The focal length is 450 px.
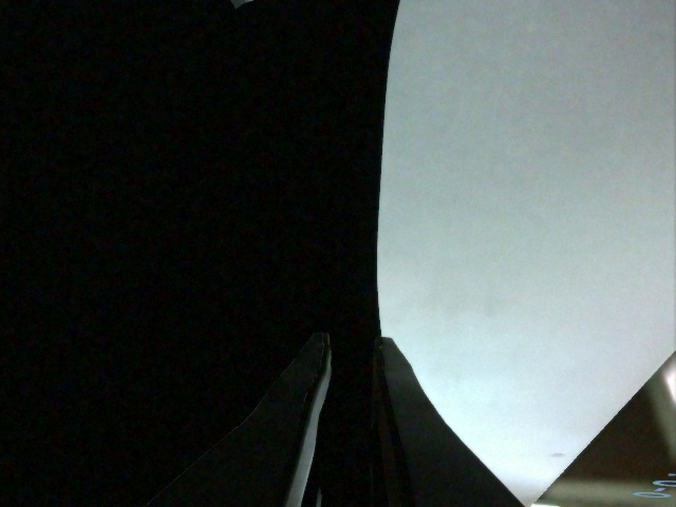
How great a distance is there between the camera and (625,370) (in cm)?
51.6

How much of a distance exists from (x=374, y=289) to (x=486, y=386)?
1.777 ft

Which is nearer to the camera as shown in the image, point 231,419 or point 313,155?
point 231,419

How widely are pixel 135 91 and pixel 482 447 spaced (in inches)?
33.79

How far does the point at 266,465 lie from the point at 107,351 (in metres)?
0.086

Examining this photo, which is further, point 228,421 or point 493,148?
point 493,148

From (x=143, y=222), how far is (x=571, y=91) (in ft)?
0.785

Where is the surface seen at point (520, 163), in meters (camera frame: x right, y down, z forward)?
(0.121, -0.060, 0.297)

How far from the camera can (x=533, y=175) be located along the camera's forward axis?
0.304 metres

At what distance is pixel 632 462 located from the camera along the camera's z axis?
0.919 meters

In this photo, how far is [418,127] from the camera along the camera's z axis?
0.283m

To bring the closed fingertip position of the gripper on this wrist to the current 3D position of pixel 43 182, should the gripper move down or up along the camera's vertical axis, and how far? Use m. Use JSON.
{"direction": "up", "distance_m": 0.041}

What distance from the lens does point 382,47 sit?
0.158 meters

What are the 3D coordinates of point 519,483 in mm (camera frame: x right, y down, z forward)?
(408, 518, 1006)

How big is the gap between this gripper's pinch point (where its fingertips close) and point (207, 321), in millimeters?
44

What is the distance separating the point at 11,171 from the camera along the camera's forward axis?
0.095m

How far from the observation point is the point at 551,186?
12.19 inches

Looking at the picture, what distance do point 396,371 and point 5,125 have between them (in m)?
0.095

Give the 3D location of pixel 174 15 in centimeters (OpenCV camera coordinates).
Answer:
(-5.6, -8.1, 15.2)

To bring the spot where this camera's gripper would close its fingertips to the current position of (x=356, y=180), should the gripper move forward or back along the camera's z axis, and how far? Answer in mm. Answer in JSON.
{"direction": "forward", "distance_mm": 30}

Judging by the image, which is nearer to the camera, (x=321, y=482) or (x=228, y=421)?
(x=321, y=482)

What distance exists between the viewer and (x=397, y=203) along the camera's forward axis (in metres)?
0.339

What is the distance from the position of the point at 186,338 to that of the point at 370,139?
8.0 cm

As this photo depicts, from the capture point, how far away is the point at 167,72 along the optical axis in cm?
14.6

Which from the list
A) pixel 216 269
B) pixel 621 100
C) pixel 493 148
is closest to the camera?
pixel 216 269

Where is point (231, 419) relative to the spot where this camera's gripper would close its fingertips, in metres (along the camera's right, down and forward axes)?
(-0.029, 0.016, 0.006)

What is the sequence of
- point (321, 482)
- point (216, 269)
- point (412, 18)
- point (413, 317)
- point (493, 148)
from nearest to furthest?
point (321, 482) < point (216, 269) < point (412, 18) < point (493, 148) < point (413, 317)
